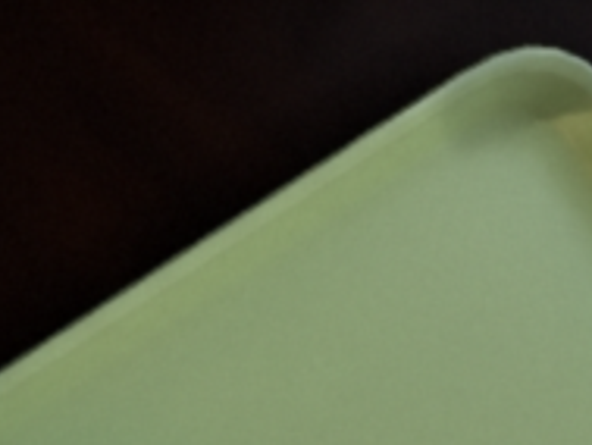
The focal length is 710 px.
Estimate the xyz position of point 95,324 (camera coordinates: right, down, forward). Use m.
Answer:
(-0.045, 0.023, 0.153)

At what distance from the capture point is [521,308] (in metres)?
0.187

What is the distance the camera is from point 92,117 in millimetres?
169

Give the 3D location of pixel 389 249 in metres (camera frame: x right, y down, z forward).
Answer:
(0.022, 0.006, 0.181)

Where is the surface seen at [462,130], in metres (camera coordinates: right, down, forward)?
(0.039, -0.023, 0.183)

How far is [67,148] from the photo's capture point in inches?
6.61

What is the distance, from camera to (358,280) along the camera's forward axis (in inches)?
7.04

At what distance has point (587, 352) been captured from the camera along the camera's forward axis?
0.190 metres

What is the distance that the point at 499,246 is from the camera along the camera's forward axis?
0.611ft

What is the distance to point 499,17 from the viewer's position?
0.627 feet

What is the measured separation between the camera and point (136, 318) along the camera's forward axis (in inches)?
6.28

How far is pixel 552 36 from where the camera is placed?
194mm
